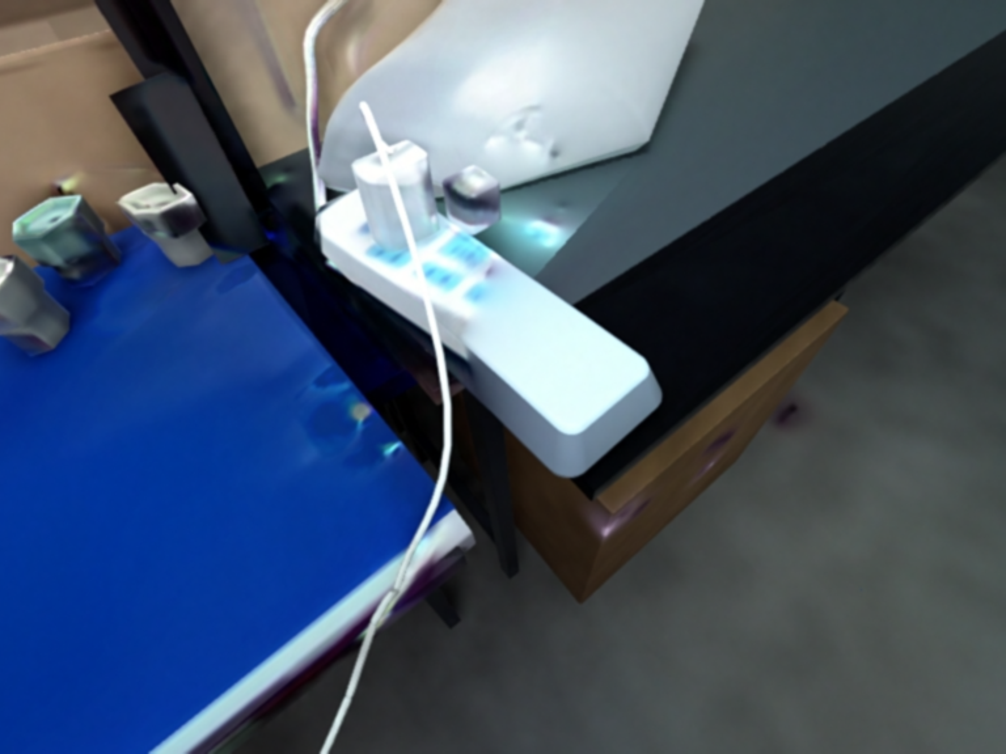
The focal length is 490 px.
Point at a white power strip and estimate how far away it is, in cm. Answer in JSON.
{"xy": [556, 410], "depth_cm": 25.9}
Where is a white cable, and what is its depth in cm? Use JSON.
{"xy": [363, 106], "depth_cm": 25.8}
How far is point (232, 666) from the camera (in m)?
0.227
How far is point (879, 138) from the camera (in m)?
0.469
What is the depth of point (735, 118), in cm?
50.0
